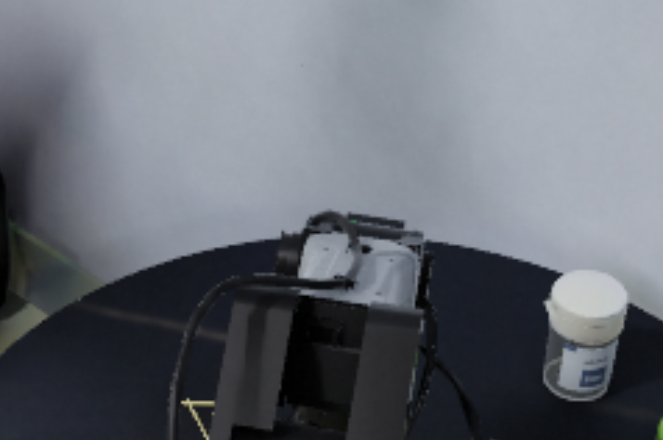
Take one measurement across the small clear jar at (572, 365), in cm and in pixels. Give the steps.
Real span ≈ 4.5 cm
Opposite edges: (546, 361), (612, 372)
Span in pixels = √((612 − 546)² + (372 − 361)²) = 67 px
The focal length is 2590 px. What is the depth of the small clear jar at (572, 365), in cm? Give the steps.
Depth = focal length × real span ÷ span in pixels = 2590 × 4.5 ÷ 67 = 174.0 cm
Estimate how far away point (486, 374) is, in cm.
181.4
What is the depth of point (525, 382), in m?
1.807
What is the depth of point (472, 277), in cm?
189.4
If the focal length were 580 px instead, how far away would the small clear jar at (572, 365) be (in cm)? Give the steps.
Depth = focal length × real span ÷ span in pixels = 580 × 4.5 ÷ 67 = 39.0 cm
